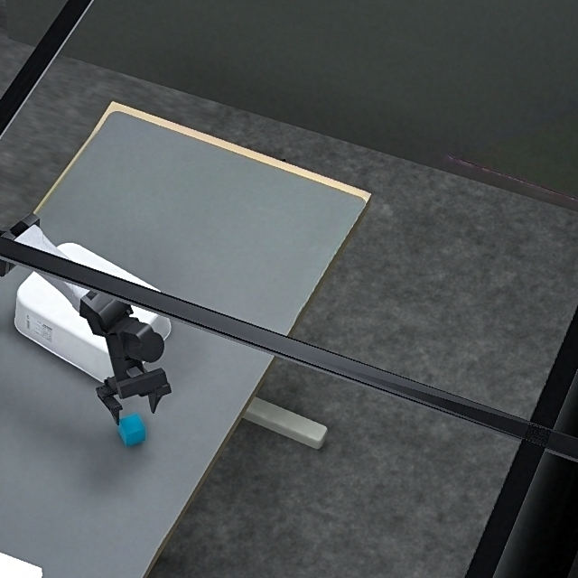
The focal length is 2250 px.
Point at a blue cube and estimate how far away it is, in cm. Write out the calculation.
Position in the image: (130, 424)
Edges: (127, 416), (136, 443)
Size in the image = √((136 − 127)² + (443 − 416)²) = 28 px
Real size ≈ 5.4 cm
Depth = focal length × real size / size in the image = 2250 × 5.4 / 28 = 433.9 cm
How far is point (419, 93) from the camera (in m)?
5.692
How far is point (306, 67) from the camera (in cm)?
576.7
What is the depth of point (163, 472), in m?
4.306
